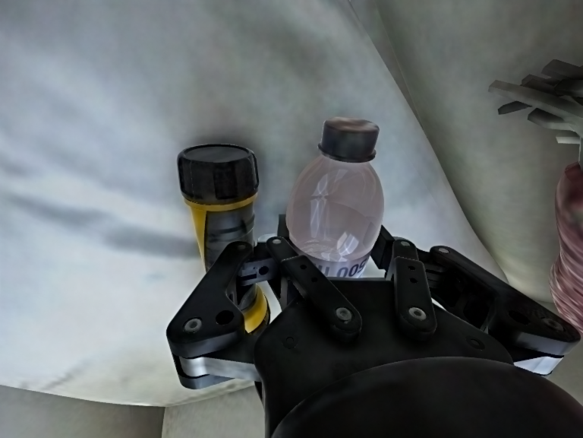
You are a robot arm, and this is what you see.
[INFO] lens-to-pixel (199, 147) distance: 6 inches
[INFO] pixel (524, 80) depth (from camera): 5 inches
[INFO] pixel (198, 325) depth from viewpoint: 3 inches
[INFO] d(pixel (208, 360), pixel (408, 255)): 4 inches
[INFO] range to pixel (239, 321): 3 inches
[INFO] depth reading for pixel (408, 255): 4 inches
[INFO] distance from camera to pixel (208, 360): 3 inches
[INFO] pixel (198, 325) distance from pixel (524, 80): 8 inches
